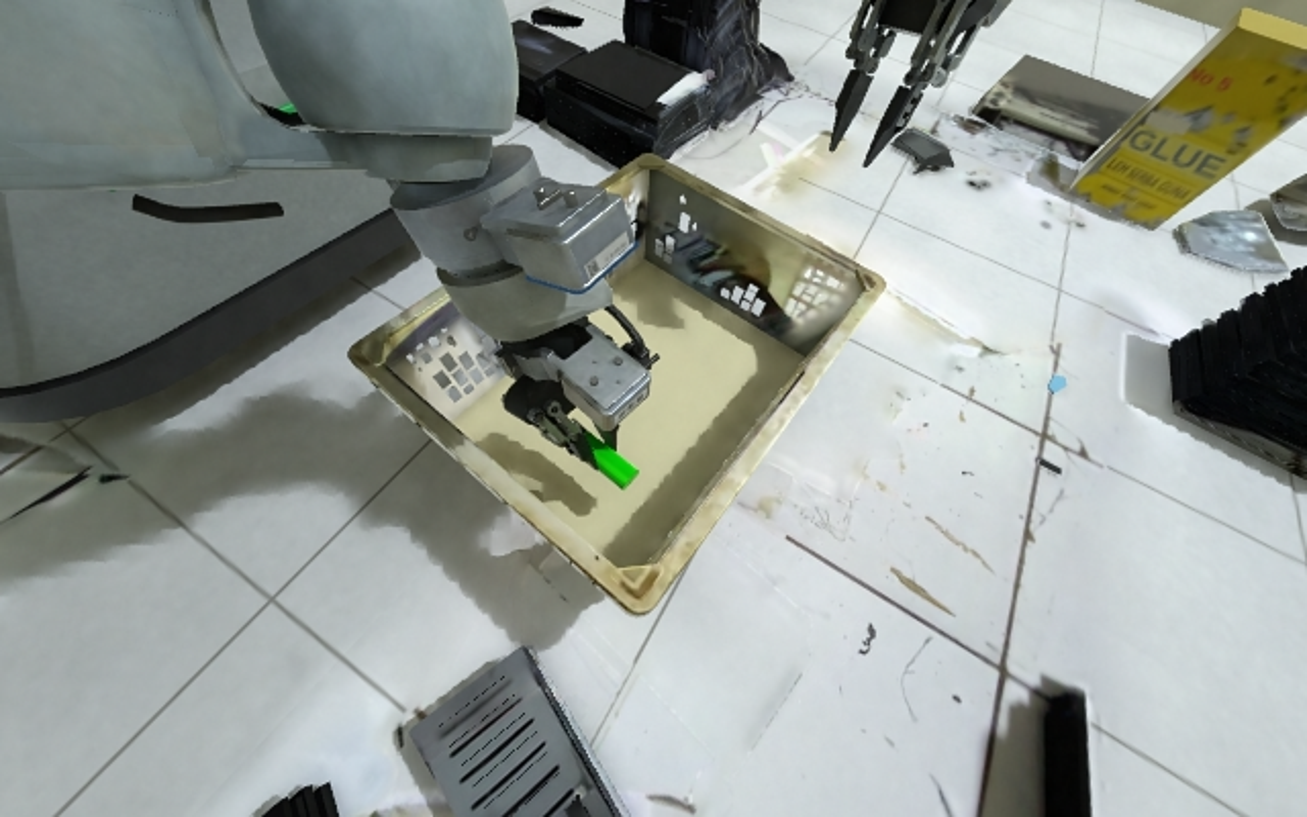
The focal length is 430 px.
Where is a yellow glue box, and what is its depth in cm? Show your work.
Pixel: (1234, 115)
Opposite edges: (1164, 86), (1241, 163)
Apparent span = √((1241 − 1164)² + (163 − 86)²) = 109 px
True span ≈ 16.9 cm
Depth = focal length × true span ÷ apparent span = 430 × 16.9 ÷ 109 = 66.7 cm
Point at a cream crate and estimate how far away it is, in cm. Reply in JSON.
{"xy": [623, 550], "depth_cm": 43.0}
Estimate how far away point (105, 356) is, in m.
0.369
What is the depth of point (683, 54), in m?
0.728
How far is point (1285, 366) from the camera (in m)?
0.501
